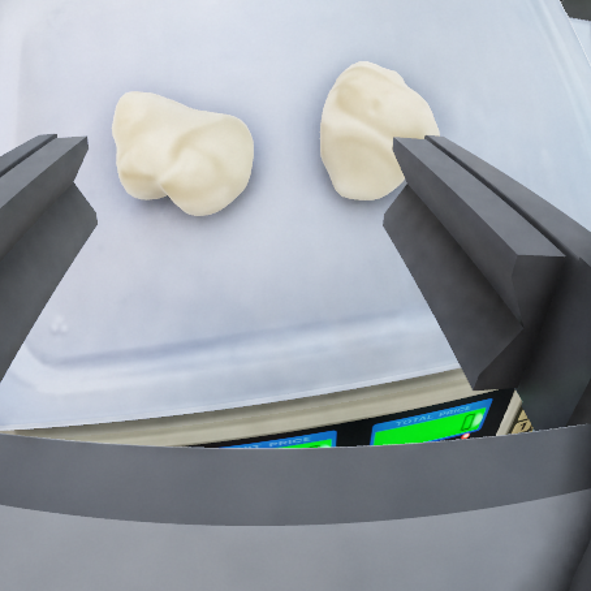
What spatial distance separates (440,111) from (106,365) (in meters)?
0.18

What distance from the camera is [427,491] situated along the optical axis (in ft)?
0.08

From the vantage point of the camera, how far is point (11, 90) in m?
0.19

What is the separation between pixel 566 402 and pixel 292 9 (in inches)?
8.53

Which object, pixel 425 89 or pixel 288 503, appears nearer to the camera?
pixel 288 503

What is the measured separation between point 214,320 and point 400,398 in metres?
0.09

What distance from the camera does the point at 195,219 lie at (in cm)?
18.7

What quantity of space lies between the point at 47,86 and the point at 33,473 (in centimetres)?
22.3

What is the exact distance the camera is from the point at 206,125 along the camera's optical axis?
0.556ft

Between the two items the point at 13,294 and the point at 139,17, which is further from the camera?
the point at 139,17

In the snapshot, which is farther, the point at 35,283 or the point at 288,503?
the point at 35,283

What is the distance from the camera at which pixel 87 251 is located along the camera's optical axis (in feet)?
0.60

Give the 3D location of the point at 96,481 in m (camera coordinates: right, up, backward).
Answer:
(-0.010, -0.010, -0.023)

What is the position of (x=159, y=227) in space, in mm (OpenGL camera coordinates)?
(-54, 27, -186)

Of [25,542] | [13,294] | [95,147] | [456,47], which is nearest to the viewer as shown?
[25,542]

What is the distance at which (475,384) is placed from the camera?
0.06 metres

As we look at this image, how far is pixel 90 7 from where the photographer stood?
19.8 cm

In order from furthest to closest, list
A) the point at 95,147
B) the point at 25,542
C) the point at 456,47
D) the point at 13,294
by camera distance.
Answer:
1. the point at 456,47
2. the point at 95,147
3. the point at 13,294
4. the point at 25,542

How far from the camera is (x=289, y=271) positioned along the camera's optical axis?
18.9 cm

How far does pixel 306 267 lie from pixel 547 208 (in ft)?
0.42

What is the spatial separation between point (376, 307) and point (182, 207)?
0.08 m

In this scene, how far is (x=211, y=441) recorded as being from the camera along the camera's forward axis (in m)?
0.20

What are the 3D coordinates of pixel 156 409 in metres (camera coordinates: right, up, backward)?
(-0.052, -0.044, -0.176)
